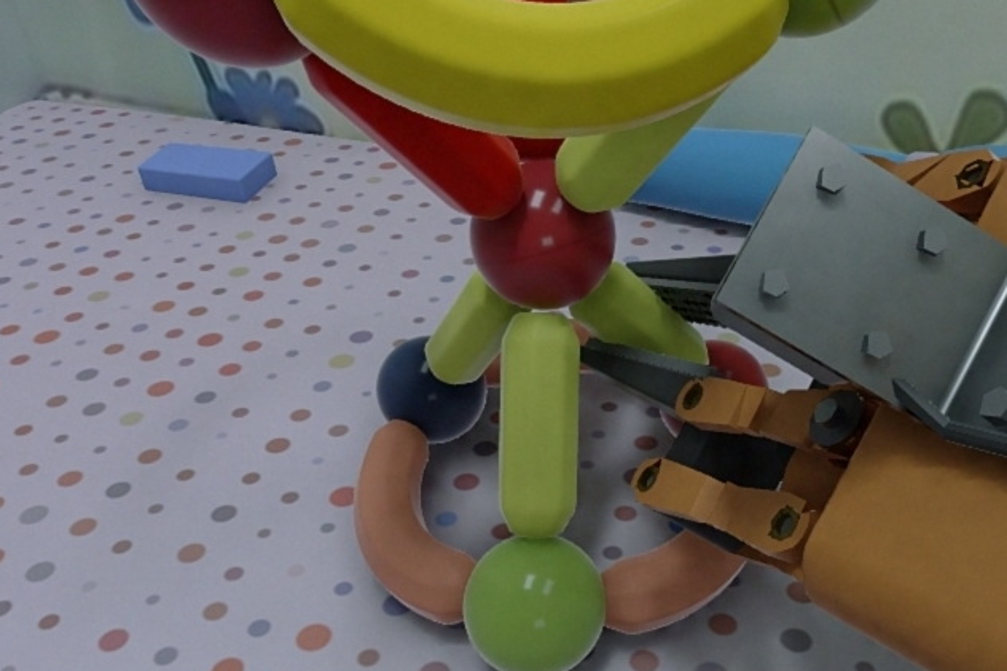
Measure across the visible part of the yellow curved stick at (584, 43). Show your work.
Actual size: about 6.8 cm
Opposite edges: (302, 43), (773, 43)
Size in the image = 773 - 302 = 471 px
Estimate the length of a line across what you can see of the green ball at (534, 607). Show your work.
Actual size: about 3.3 cm
Opposite edges: (464, 607), (605, 607)
Size in the image = 605 - 464 = 141 px
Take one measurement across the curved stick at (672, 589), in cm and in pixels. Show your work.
Actual size: about 1.8 cm
Opposite edges: (654, 549), (685, 616)
Size in the image = sqrt((685 - 654)^2 + (616 - 549)^2) = 74 px
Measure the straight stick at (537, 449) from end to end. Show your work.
Actual size: about 5.3 cm
Opposite edges: (536, 538), (541, 312)
Size in the image = sqrt((541 - 536)^2 + (538 - 312)^2) = 226 px
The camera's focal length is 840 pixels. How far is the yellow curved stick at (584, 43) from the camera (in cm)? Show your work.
Depth = focal length * actual size / size in the image = 840 * 6.8 / 471 = 12.1 cm
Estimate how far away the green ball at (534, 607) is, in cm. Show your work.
Depth = focal length * actual size / size in the image = 840 * 3.3 / 141 = 19.7 cm
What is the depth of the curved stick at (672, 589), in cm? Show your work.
Depth = focal length * actual size / size in the image = 840 * 1.8 / 74 = 20.4 cm
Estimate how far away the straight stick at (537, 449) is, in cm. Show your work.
Depth = focal length * actual size / size in the image = 840 * 5.3 / 226 = 19.7 cm
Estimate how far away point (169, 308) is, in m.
0.350
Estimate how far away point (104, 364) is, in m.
0.322
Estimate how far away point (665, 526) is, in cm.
24.7
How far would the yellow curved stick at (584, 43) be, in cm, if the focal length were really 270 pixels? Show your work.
Depth = focal length * actual size / size in the image = 270 * 6.8 / 471 = 3.9 cm
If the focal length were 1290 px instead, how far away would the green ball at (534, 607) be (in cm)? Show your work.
Depth = focal length * actual size / size in the image = 1290 * 3.3 / 141 = 30.2 cm
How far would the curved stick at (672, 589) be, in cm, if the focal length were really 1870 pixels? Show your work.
Depth = focal length * actual size / size in the image = 1870 * 1.8 / 74 = 45.5 cm
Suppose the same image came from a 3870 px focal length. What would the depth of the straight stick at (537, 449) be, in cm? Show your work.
Depth = focal length * actual size / size in the image = 3870 * 5.3 / 226 = 90.8 cm
